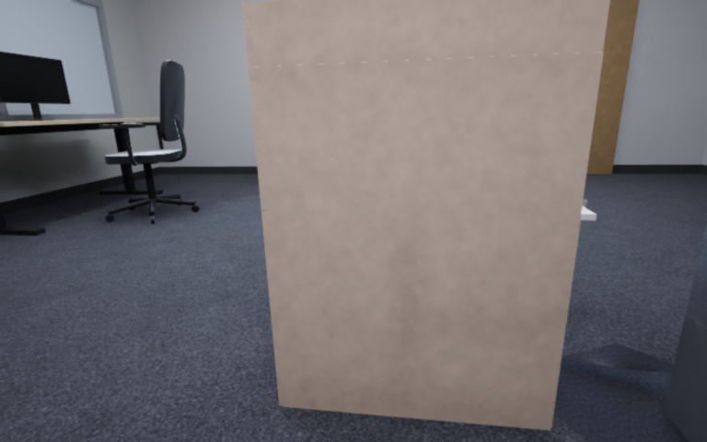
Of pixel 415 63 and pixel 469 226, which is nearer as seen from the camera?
pixel 415 63

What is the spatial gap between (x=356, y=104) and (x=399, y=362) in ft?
1.970

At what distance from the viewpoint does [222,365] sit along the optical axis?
1.190 meters

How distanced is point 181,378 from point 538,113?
3.785ft

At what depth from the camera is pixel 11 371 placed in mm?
1184

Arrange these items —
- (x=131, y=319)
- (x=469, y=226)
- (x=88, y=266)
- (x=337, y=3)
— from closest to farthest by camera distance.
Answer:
(x=337, y=3), (x=469, y=226), (x=131, y=319), (x=88, y=266)

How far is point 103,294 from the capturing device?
5.537 feet

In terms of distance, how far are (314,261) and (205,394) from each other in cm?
53.1

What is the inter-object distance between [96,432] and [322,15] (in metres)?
1.095

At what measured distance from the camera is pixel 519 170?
0.769m

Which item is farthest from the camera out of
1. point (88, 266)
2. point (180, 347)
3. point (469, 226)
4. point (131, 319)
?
point (88, 266)

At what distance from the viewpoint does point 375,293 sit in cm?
88.7

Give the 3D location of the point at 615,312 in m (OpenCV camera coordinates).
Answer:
(0.970, 0.339, 1.435)

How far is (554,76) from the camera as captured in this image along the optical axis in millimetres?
715

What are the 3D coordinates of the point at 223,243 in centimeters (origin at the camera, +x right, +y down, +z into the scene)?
(-77.8, 13.5, 231.2)

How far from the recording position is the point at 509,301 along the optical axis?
0.846 meters

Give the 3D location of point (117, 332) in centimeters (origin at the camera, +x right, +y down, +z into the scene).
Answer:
(-84.3, 39.9, 138.2)

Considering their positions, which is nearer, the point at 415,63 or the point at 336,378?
the point at 415,63

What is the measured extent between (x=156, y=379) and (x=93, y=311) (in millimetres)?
622

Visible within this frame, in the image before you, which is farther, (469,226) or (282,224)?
(282,224)

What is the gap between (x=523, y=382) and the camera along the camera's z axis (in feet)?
2.935

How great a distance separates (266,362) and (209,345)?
23.2cm

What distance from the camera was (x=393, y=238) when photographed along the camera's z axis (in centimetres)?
84.4
